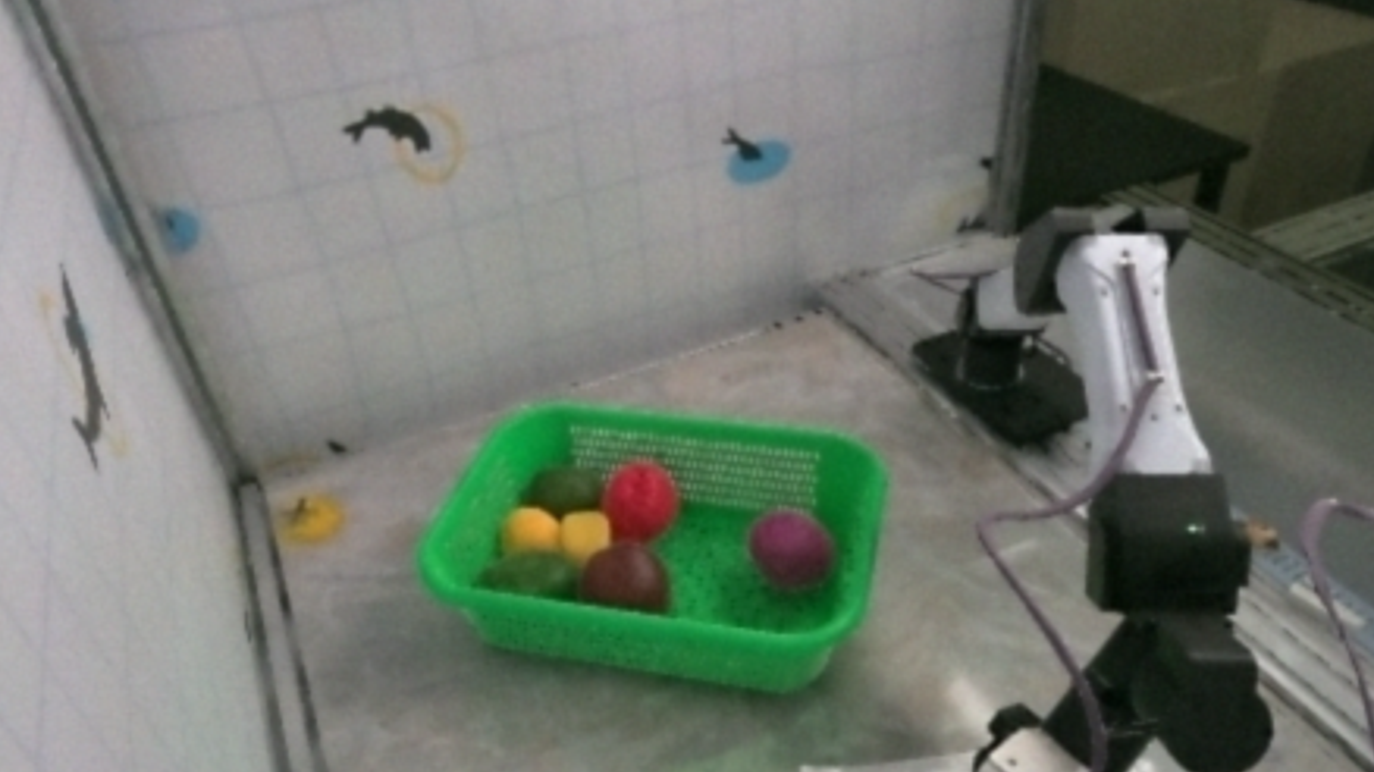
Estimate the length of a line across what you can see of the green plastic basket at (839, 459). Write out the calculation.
Physical span ≈ 37.3 cm
Edges: (446, 503), (871, 572)
Apparent span = √((871 - 446)² + (572 - 503)²) = 431 px
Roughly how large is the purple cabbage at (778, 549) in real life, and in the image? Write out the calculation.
Physical span ≈ 7.5 cm
Edges: (747, 549), (834, 549)
Apparent span = 834 - 747 = 87 px
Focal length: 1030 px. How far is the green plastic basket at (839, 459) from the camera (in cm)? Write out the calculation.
Distance from the camera = focal length · physical span / apparent span = 1030 · 37.3 / 431 = 89.1 cm
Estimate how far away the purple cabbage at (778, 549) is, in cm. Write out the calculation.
Distance from the camera = focal length · physical span / apparent span = 1030 · 7.5 / 87 = 88.8 cm
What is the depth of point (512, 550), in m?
0.95
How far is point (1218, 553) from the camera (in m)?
0.60
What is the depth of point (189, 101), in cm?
94.4
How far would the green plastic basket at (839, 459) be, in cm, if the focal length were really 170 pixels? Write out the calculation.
Distance from the camera = focal length · physical span / apparent span = 170 · 37.3 / 431 = 14.7 cm
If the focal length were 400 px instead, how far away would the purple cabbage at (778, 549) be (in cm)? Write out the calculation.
Distance from the camera = focal length · physical span / apparent span = 400 · 7.5 / 87 = 34.5 cm
